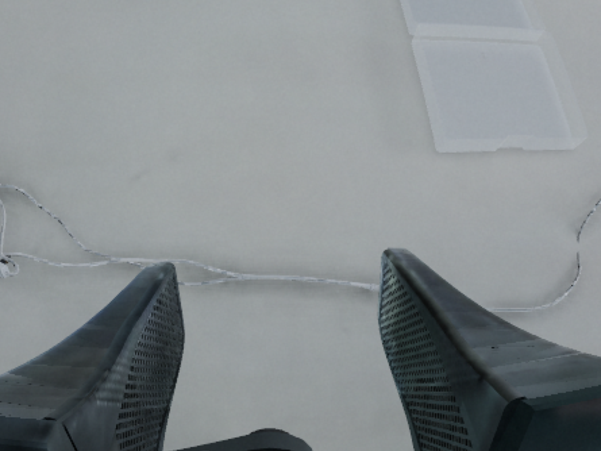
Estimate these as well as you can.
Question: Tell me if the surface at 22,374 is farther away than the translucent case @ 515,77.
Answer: nope

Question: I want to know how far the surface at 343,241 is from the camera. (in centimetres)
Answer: 28.5

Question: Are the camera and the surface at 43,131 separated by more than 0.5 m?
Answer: nope

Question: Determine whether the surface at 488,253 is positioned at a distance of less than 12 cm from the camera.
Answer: nope

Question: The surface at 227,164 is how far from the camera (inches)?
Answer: 11.6

